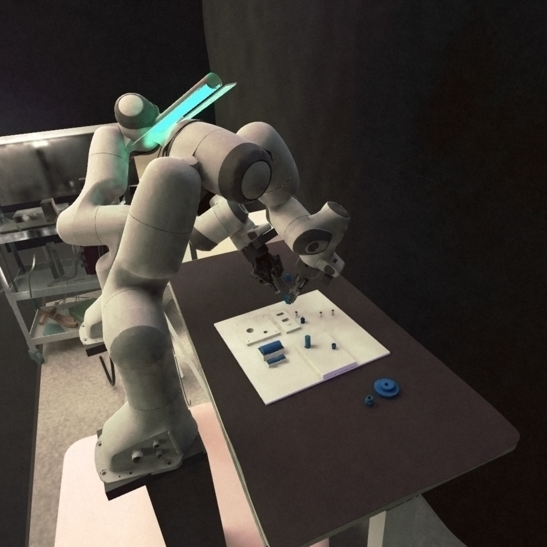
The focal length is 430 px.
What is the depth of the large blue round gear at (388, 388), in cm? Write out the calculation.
Real size ≈ 6.0 cm
Edge pixels: (374, 386), (398, 391)
Size in pixels = sqrt((398 - 374)^2 + (391 - 386)^2) = 25 px
Depth = focal length * real size / size in pixels = 430 * 6.0 / 25 = 103.2 cm
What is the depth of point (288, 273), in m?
1.607
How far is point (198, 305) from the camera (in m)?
1.457
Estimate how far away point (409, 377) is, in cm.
110.1
